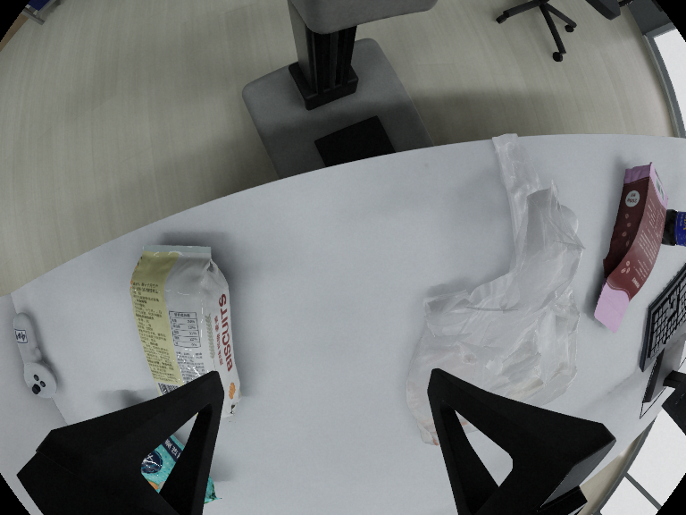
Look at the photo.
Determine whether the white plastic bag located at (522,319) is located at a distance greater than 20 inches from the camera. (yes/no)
No
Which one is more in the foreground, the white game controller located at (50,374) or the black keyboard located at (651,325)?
white game controller
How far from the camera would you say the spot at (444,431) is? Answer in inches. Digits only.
3.5
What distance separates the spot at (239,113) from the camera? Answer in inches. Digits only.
34.7
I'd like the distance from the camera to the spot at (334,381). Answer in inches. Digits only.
9.6
